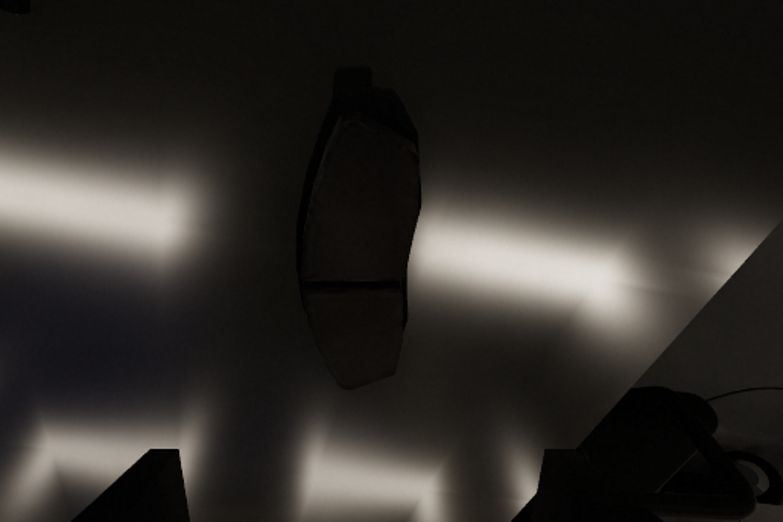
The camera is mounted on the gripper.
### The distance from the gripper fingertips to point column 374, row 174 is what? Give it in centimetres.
about 7.3 centimetres

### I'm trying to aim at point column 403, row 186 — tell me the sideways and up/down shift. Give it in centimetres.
right 1.2 centimetres; up 5.7 centimetres

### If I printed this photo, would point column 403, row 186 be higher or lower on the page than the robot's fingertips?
higher

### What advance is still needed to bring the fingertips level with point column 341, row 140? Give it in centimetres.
about 3.8 centimetres

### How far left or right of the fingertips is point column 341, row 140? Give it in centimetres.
left 0.4 centimetres

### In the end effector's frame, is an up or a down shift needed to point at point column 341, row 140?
up

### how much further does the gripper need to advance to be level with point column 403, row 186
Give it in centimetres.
about 4.2 centimetres

